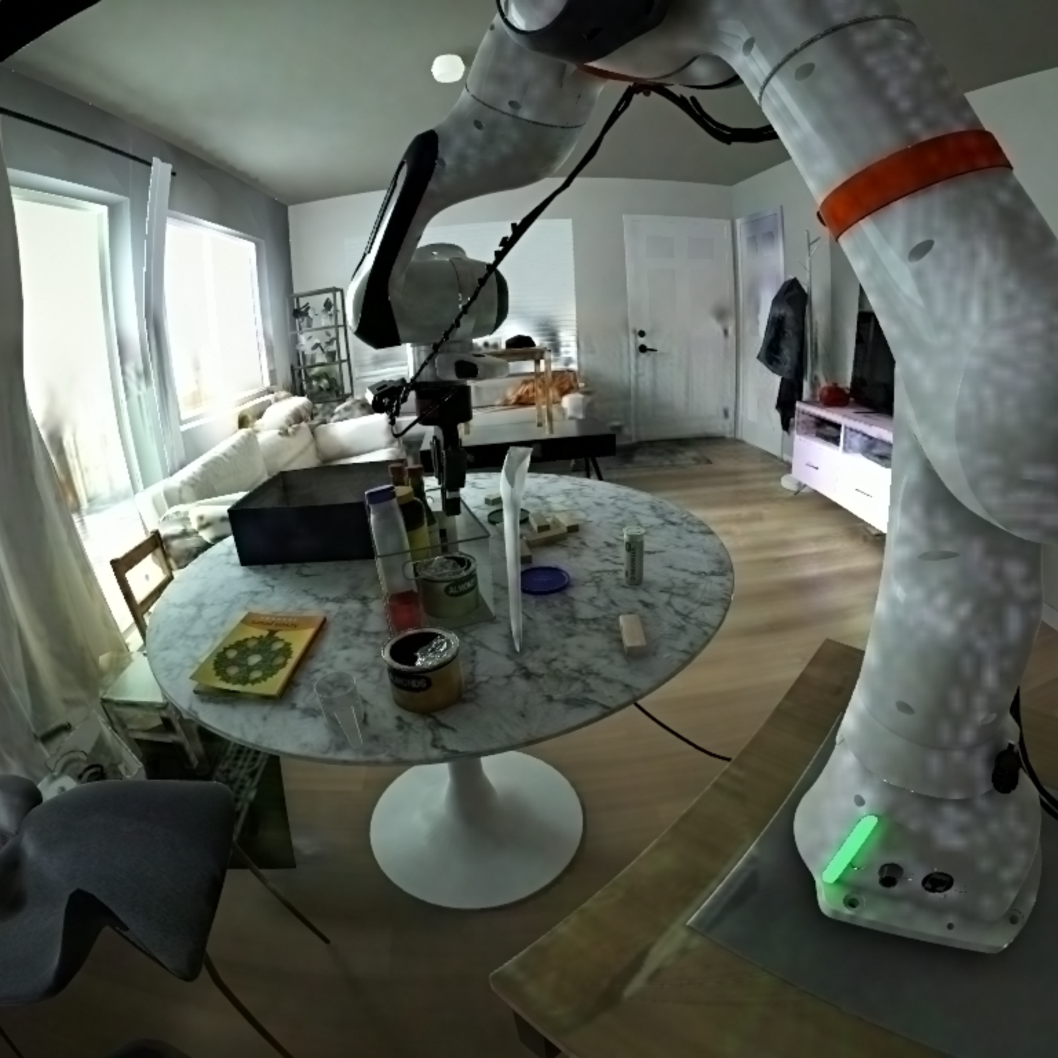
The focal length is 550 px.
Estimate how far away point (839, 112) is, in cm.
17.5
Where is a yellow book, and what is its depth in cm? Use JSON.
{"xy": [270, 670], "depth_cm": 63.7}
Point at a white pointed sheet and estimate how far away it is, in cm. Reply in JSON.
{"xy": [507, 484], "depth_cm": 57.2}
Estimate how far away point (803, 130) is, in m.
0.198
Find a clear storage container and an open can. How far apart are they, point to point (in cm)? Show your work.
Clear storage container: pixel (464, 602), depth: about 73.0 cm
Open can: pixel (416, 693), depth: about 56.2 cm
Difference across the image: about 8.4 cm
Depth difference = 73.0 - 56.2 = 16.8 cm
Total distance = sqrt(difference across the image^2 + depth difference^2) = sqrt(8.4^2 + 16.8^2) = 18.8 cm
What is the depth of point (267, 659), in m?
0.660
